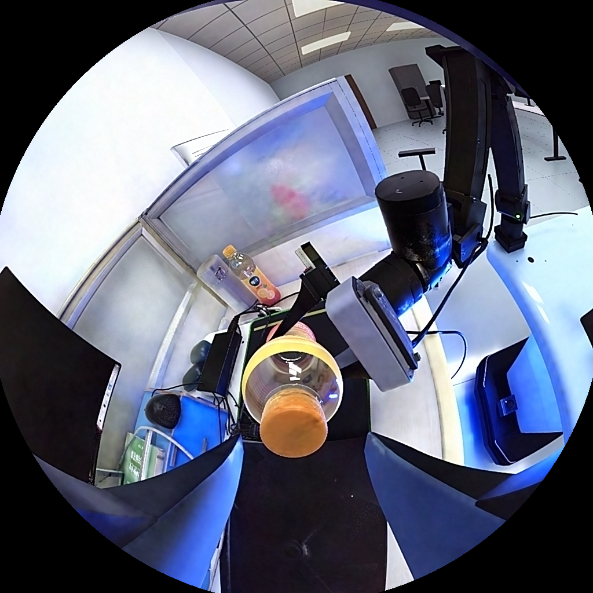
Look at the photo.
the orange juice bottle at (248, 270) depth value (mm): 527
viewer distance to the surface at (376, 395) (mm): 326
distance to the surface at (345, 208) minus distance to the surface at (474, 229) (mm): 308
the surface at (372, 134) camera distance (mm): 325
